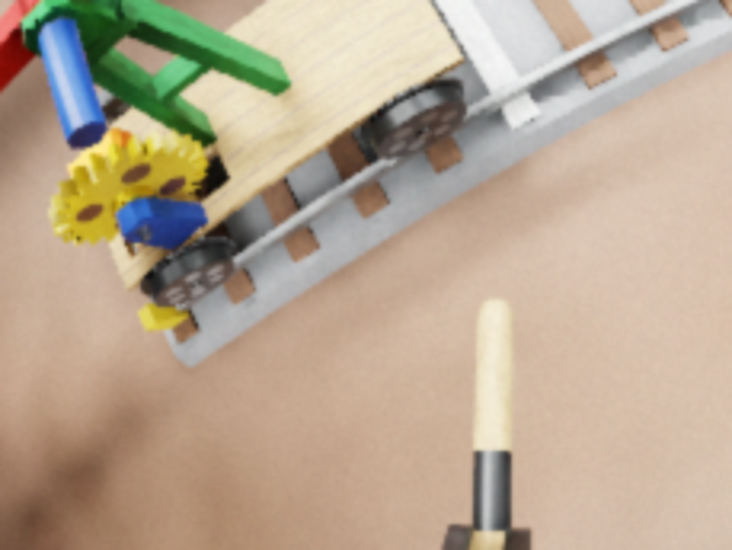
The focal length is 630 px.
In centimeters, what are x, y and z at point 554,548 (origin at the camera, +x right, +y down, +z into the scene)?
(9.5, 14.6, 30.0)

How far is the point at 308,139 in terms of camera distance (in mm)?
283

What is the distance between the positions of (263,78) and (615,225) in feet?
0.601

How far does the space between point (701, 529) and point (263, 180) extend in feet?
0.927

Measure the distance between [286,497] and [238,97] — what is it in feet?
0.715

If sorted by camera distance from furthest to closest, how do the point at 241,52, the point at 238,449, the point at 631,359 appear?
the point at 238,449
the point at 631,359
the point at 241,52

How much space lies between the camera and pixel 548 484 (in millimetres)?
302

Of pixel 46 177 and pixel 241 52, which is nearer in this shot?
pixel 241 52

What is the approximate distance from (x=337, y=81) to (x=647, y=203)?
163mm

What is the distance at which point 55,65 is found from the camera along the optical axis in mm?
161

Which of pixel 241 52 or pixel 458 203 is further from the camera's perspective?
pixel 458 203

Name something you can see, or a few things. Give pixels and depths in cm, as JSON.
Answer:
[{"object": "black wheelset", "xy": [442, 97], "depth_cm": 26.0}, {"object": "wooden platform", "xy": [327, 17], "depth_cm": 28.4}, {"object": "gear", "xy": [81, 193], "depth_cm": 24.2}, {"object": "blue cylinder", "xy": [71, 103], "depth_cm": 15.9}]

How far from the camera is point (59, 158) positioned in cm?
41.4

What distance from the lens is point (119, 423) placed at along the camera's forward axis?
0.390 m

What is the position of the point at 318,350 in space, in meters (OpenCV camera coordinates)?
(-0.027, 0.040, 0.344)

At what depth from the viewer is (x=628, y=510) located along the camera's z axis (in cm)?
28.8

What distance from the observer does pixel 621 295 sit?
0.962ft

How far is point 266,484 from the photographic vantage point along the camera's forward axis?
354 millimetres
